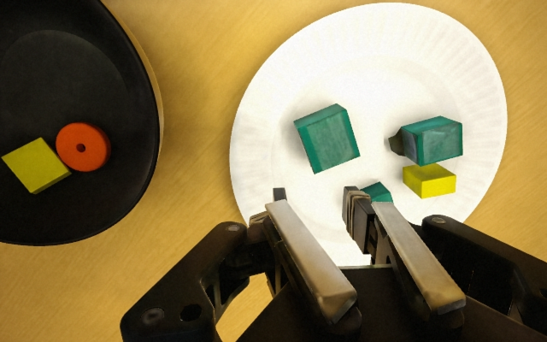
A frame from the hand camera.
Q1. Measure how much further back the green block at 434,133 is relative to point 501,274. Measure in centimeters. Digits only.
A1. 11.6

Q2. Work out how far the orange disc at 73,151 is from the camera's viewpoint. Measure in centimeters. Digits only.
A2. 22.1

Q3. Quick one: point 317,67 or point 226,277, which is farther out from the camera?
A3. point 317,67

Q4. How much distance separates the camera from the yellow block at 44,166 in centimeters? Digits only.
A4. 21.6

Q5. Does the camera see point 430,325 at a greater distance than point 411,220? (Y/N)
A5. N.

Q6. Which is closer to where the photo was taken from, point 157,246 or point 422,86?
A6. point 422,86

